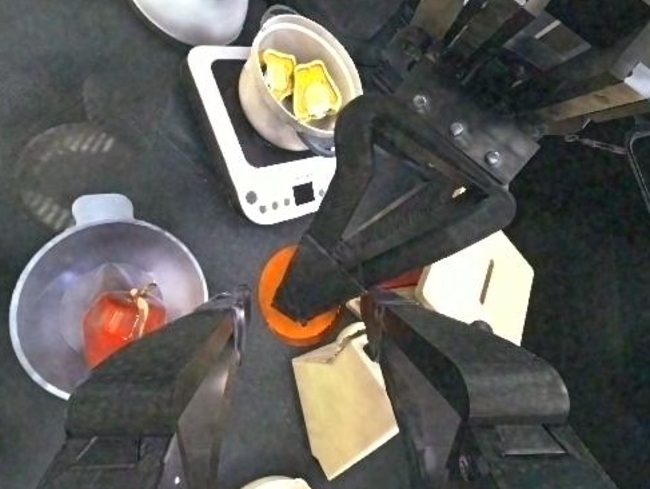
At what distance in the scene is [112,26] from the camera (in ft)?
1.032

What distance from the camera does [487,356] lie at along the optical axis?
0.079 meters

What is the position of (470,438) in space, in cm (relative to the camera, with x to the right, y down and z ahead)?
(2.7, 3.7, 7.0)

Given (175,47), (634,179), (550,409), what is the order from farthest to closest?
1. (634,179)
2. (175,47)
3. (550,409)

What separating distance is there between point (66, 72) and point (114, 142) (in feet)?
0.221

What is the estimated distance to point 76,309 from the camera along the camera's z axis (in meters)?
0.254

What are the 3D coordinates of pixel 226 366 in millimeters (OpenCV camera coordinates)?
(-32, 39, 112)

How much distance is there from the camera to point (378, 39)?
1.647 ft

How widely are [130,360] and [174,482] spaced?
0.085ft

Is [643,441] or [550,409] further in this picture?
[643,441]

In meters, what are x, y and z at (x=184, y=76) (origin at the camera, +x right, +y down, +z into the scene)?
(-0.134, -0.159, 0.325)

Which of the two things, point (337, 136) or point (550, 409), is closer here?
point (550, 409)

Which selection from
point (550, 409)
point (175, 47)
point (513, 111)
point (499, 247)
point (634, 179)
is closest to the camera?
point (550, 409)

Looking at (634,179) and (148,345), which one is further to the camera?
(634,179)

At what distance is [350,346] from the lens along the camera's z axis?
10.87 inches

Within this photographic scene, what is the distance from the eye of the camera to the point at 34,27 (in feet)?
0.905

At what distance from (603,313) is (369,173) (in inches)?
19.18

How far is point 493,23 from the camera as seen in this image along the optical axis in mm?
65

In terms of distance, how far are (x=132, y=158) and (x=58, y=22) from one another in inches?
5.13

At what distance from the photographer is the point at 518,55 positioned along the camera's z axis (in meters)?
0.094

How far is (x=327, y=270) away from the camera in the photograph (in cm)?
11.7

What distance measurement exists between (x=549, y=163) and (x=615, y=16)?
2.228 feet

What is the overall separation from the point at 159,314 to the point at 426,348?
0.212 metres
